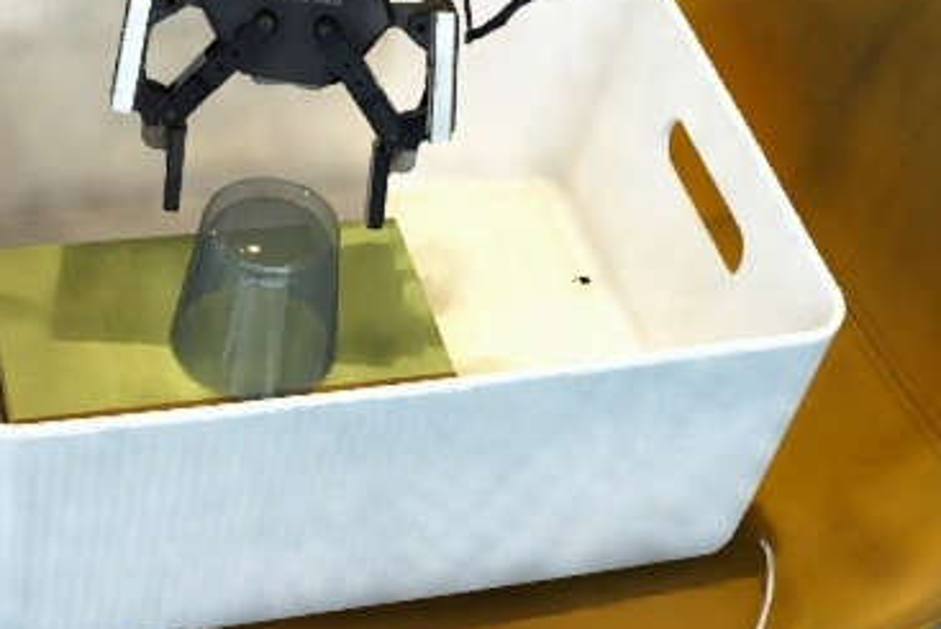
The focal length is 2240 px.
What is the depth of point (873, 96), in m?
1.162
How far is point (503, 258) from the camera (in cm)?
117.7
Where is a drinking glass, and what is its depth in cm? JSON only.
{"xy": [262, 301], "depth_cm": 97.8}
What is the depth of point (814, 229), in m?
1.206
